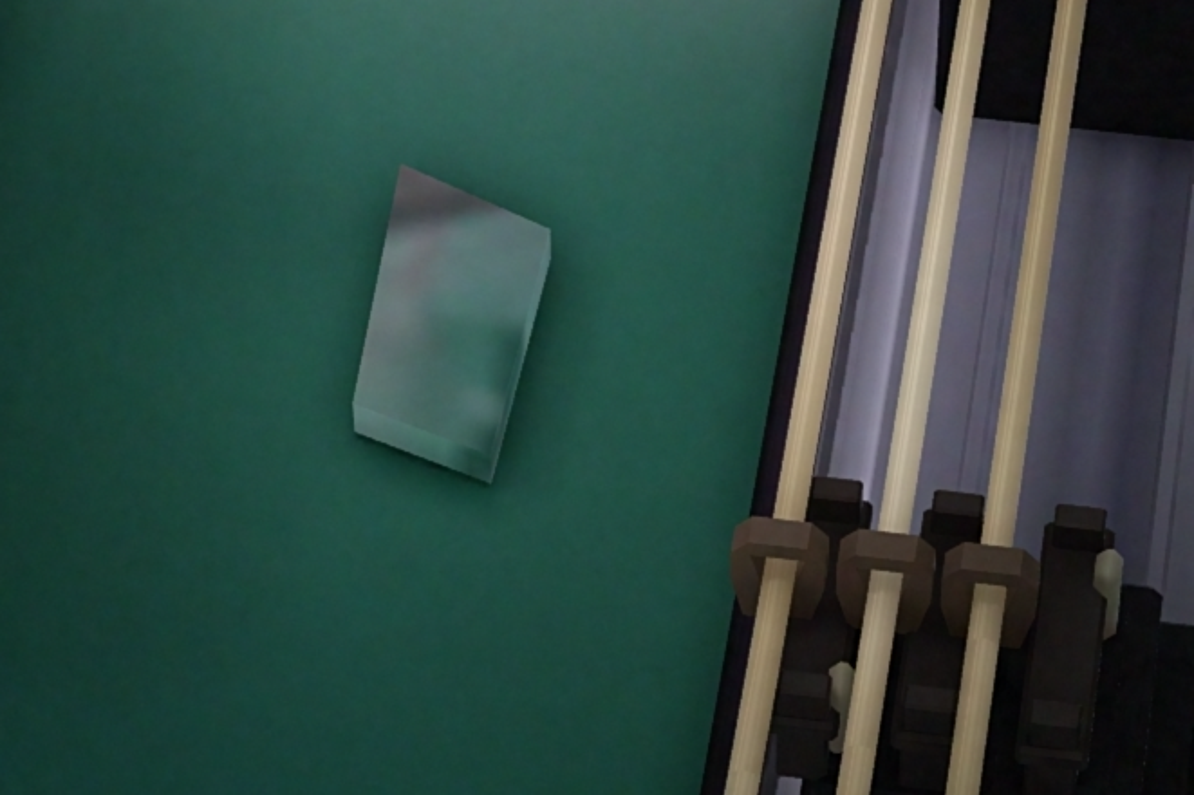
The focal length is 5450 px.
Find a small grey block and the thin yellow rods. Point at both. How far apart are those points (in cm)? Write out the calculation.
Small grey block: at (450, 362), depth ≈ 58.5 cm
Thin yellow rods: at (1050, 125), depth ≈ 51.7 cm
Offset across the image ≈ 6.2 cm
Depth offset = 58.5 - 51.7 = 6.8 cm
Distance = sqrt(offset across the image^2 + depth offset^2) = sqrt(6.2^2 + 6.8^2) = 9.2 cm
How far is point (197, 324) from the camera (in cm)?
59.6
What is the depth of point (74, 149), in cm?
61.4
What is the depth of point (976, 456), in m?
0.576
